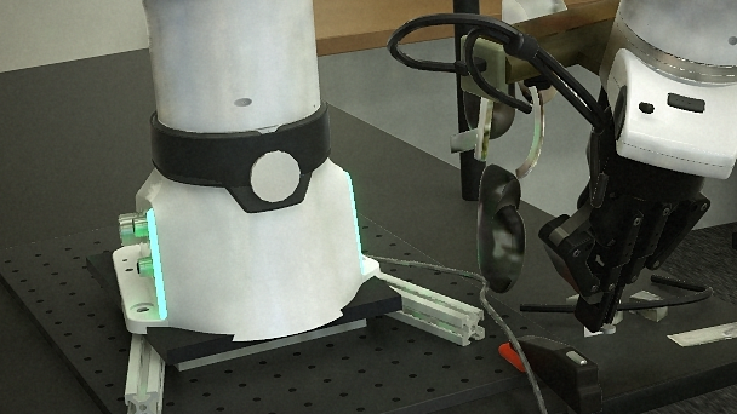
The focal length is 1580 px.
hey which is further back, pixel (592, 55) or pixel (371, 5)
pixel (371, 5)
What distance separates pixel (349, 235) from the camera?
approximately 43.3 inches
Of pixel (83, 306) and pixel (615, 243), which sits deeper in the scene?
pixel (83, 306)
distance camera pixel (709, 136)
approximately 33.7 inches
